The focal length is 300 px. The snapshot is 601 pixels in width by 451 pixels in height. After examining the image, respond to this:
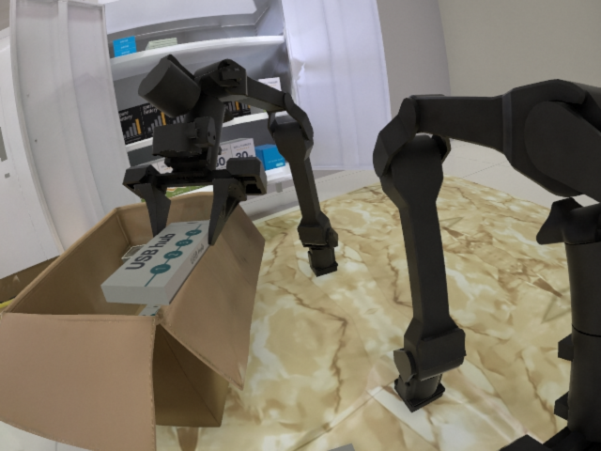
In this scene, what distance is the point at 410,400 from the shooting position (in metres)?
0.381

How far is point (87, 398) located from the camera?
0.234 m

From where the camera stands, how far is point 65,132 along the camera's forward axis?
631 millimetres

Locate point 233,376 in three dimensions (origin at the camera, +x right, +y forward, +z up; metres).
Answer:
(-0.090, 0.355, -0.202)

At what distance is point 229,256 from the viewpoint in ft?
1.747

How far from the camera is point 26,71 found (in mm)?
464

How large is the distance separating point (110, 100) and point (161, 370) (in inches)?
35.08

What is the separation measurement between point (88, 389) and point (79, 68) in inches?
35.48

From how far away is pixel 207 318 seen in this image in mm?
367

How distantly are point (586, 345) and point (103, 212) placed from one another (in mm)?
1035

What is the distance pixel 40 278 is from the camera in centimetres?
39.6

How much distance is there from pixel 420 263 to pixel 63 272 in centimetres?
64.4

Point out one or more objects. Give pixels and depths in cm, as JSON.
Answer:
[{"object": "usb hub box", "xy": [149, 275], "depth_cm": 23.1}]

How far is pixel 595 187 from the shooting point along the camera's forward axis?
76mm

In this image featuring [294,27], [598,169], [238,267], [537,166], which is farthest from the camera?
[294,27]

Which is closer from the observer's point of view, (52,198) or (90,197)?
(52,198)

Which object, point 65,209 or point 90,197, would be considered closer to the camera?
point 65,209

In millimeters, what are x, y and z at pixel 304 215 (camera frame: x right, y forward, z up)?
(10, 720, 24)
